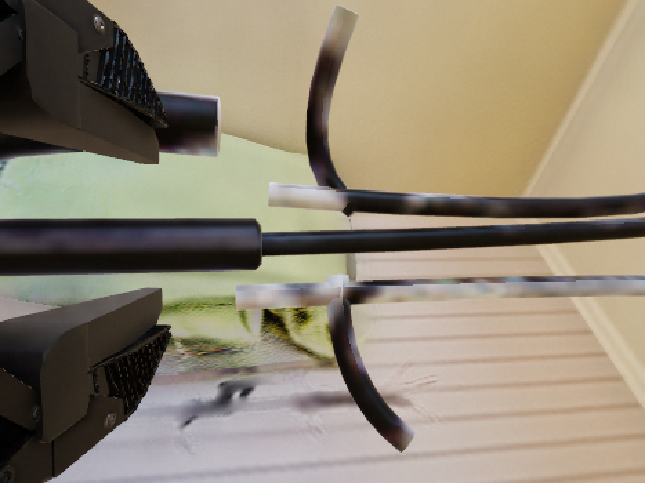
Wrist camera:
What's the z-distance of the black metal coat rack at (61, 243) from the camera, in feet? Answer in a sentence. The z-distance from the camera to the black metal coat rack at (61, 243) is 0.8 ft.
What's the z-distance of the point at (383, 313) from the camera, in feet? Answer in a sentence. The z-distance from the camera to the point at (383, 313) is 6.5 ft.
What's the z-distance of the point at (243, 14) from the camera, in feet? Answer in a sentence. The z-distance from the camera to the point at (243, 14) is 5.5 ft.
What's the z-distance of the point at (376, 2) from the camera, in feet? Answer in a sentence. The z-distance from the camera to the point at (376, 2) is 5.6 ft.
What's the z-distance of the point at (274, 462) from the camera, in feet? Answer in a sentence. The z-distance from the camera to the point at (274, 462) is 4.8 ft.
